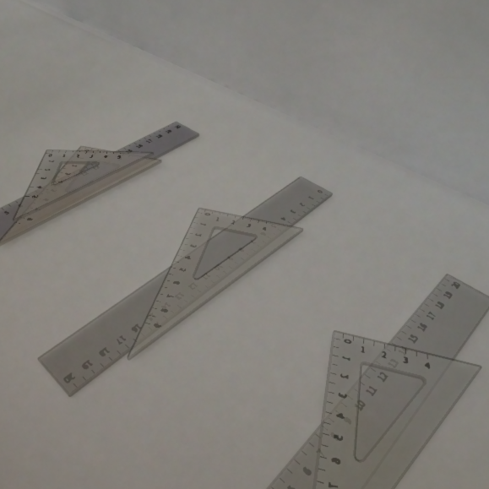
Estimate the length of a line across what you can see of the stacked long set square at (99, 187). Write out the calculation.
Physical span ≈ 12.0 cm
Edge pixels: (0, 237), (157, 158)
Span in the image = √((157 - 0)² + (237 - 158)²) = 176 px
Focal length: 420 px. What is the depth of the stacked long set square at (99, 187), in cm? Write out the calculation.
Distance from the camera = focal length · physical span / span in the image = 420 · 12.0 / 176 = 28.6 cm
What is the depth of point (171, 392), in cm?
19.5
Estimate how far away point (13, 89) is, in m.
0.381
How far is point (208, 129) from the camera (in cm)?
34.1
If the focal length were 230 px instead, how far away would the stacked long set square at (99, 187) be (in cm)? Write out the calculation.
Distance from the camera = focal length · physical span / span in the image = 230 · 12.0 / 176 = 15.7 cm
